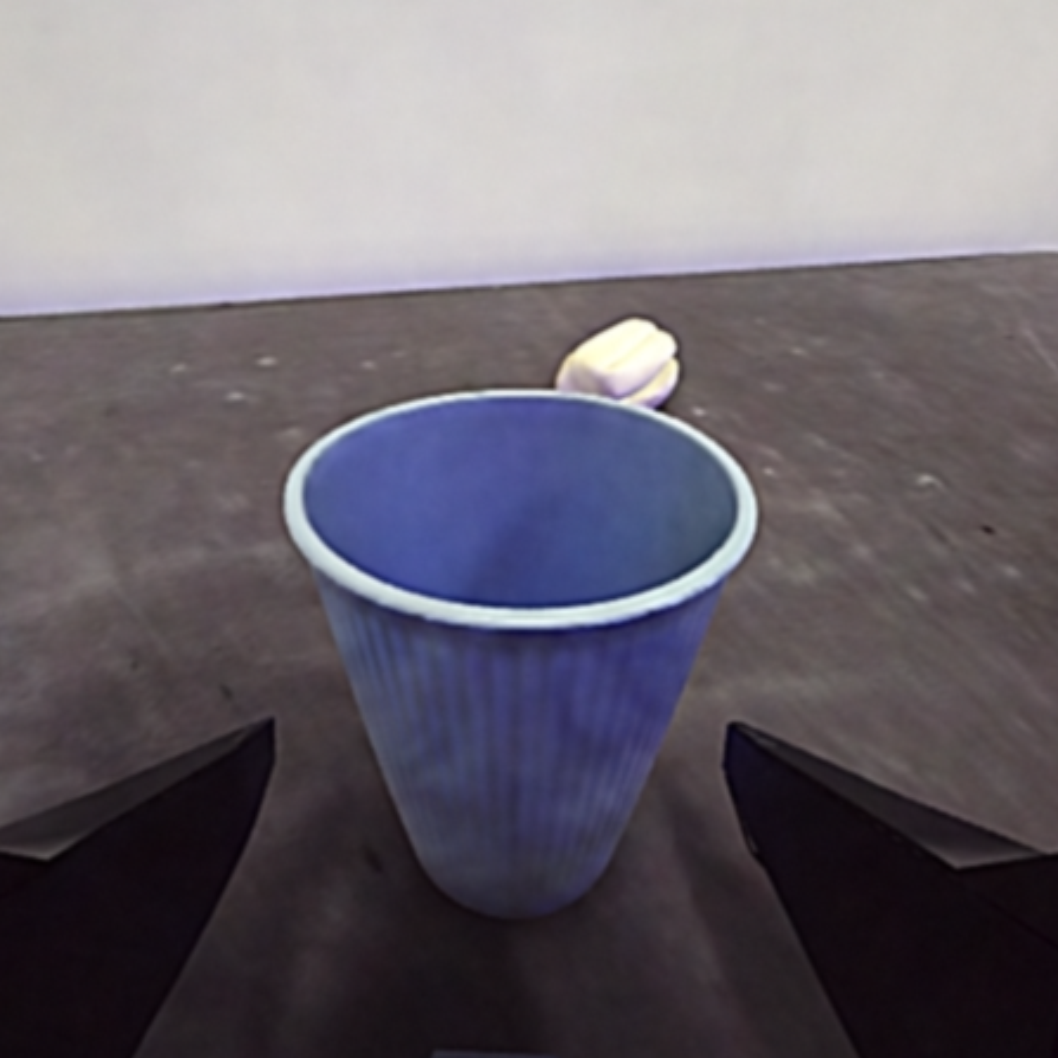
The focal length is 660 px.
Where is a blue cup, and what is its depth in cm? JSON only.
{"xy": [493, 727], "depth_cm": 10.4}
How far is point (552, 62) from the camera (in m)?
0.600
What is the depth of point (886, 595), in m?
0.258
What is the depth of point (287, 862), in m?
0.170
